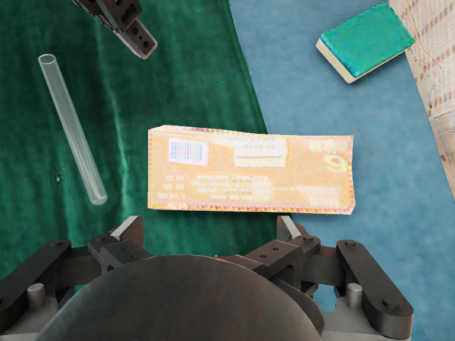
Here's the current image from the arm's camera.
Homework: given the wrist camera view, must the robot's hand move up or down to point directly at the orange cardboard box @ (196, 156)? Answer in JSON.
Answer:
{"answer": "up"}
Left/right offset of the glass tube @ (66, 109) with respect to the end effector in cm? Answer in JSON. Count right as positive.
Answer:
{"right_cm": -18.1}
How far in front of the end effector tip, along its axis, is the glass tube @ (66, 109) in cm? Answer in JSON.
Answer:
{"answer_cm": 17.5}
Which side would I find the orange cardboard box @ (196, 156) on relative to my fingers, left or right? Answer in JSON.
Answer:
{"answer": "left"}
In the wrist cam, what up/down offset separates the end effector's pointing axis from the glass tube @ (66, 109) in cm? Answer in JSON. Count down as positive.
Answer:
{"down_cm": -8.4}
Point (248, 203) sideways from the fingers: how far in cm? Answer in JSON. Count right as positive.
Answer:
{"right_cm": 3.3}
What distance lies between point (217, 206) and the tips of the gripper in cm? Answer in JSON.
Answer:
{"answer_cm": 12.1}
